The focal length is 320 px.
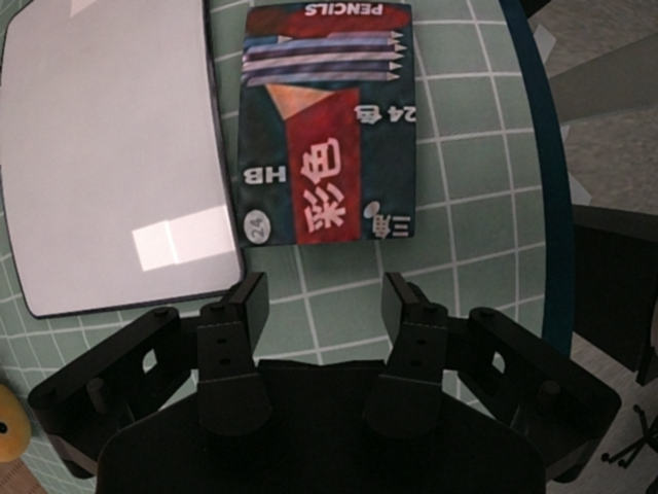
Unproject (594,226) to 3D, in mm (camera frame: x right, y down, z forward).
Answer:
(302, -23, 276)

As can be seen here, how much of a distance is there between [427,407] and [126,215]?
0.649ft

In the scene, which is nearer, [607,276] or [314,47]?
[314,47]

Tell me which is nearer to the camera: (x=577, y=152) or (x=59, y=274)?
(x=59, y=274)

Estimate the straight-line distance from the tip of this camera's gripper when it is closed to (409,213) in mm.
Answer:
63

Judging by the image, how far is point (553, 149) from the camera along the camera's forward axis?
17.0cm

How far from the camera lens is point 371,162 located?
15.9cm

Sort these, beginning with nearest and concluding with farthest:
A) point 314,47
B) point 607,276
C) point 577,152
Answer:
point 314,47 → point 607,276 → point 577,152

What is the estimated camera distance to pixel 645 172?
85.0 centimetres

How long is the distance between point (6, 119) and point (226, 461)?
32.0 centimetres

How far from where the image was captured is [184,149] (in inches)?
6.57

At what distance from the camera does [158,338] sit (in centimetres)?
8.3

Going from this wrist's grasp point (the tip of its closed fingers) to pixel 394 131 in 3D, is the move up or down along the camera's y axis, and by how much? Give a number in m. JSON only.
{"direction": "up", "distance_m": 0.081}

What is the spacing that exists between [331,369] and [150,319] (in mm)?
59

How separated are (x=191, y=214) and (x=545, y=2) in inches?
24.53

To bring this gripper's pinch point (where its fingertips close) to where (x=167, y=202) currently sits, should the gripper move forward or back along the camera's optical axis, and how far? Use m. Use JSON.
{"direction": "forward", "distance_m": 0.031}

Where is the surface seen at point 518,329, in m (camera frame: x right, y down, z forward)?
(0.056, 0.024, 0.081)

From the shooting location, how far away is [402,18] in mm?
143

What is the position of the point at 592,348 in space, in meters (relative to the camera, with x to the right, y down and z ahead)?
(1.120, 0.430, 0.987)

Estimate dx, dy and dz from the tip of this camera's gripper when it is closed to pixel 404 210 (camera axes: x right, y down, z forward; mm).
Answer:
(41, -41, 22)

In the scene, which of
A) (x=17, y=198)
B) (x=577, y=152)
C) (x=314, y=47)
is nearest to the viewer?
(x=314, y=47)

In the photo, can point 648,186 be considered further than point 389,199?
Yes

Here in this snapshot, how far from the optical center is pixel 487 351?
9.0 centimetres

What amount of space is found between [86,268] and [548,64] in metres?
1.287

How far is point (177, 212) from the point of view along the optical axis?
0.173 m

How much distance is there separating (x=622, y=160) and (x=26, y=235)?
5.192ft

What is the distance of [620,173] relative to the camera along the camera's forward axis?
0.856 m
